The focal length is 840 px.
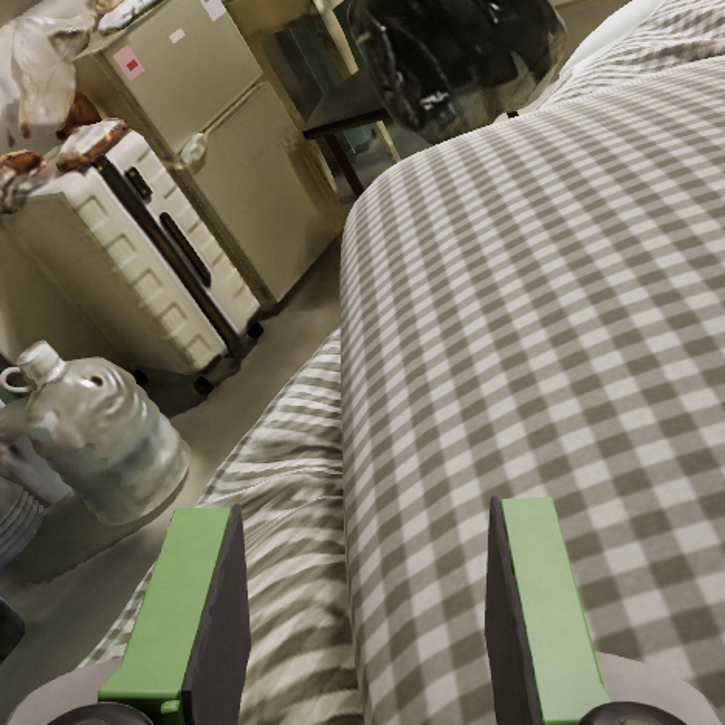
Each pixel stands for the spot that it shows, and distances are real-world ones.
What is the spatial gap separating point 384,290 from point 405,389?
11.5cm

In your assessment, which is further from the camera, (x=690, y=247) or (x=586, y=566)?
(x=690, y=247)

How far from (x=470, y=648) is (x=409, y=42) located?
5.291 feet

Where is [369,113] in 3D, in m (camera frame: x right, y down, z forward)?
(0.016, -0.582, 1.966)

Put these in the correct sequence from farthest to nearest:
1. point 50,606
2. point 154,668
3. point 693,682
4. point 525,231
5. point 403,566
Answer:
point 50,606
point 525,231
point 403,566
point 693,682
point 154,668

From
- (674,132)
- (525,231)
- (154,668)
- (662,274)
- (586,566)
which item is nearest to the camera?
(154,668)

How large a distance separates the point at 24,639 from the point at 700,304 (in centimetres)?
184.6

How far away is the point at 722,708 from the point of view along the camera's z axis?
215 millimetres

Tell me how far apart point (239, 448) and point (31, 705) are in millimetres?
644

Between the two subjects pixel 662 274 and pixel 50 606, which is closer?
pixel 662 274

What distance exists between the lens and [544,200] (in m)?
0.452

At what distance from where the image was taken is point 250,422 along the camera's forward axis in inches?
81.56

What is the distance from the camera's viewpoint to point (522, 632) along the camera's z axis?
0.091 metres

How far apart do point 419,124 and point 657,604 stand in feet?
5.308

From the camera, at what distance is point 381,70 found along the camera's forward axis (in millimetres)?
1718

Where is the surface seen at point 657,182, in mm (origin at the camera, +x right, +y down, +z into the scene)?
(145, -89, 413)

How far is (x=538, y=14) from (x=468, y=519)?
169.3cm

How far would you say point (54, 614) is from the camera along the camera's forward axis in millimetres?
1846

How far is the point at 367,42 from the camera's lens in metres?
1.717

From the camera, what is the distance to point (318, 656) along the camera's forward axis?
42.0 cm

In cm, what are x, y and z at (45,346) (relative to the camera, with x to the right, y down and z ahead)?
(-68.0, -3.5, 180.5)

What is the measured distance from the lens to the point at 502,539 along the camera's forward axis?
10.6 cm

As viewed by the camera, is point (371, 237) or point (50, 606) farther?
point (50, 606)
